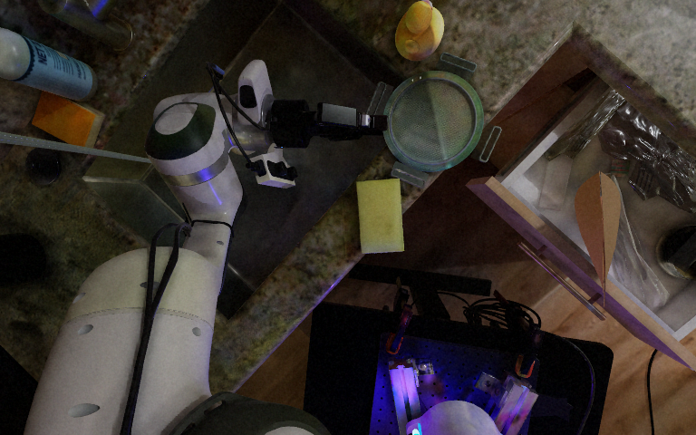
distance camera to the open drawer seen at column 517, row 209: 19.1 inches
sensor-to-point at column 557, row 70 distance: 21.0 inches
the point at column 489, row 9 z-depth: 16.8 inches
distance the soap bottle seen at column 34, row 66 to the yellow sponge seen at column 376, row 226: 21.6 inches
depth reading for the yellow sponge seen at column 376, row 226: 17.8 inches
